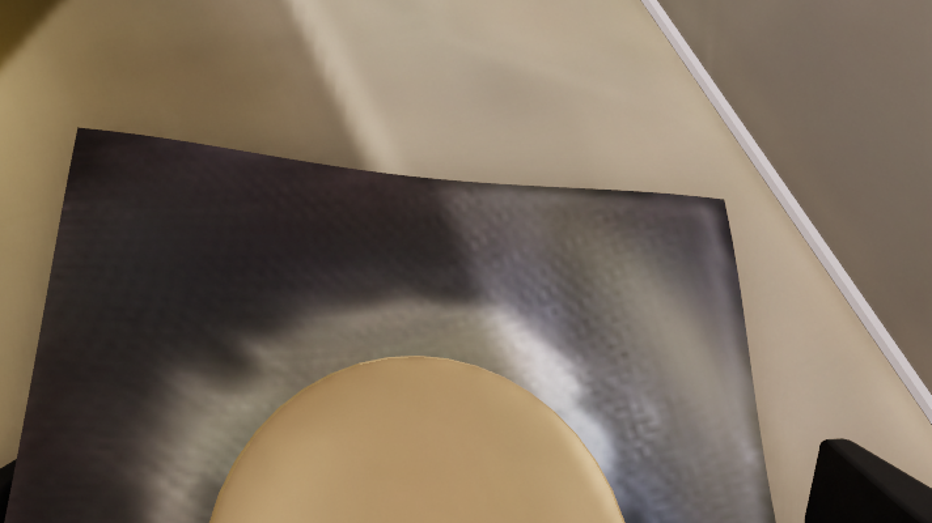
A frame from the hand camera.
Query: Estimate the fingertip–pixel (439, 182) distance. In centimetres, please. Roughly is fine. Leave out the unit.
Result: 4
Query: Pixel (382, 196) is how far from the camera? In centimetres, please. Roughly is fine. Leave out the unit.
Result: 13
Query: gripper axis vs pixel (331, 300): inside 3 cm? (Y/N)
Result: Y
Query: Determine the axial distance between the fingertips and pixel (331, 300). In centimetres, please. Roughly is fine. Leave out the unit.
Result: 2
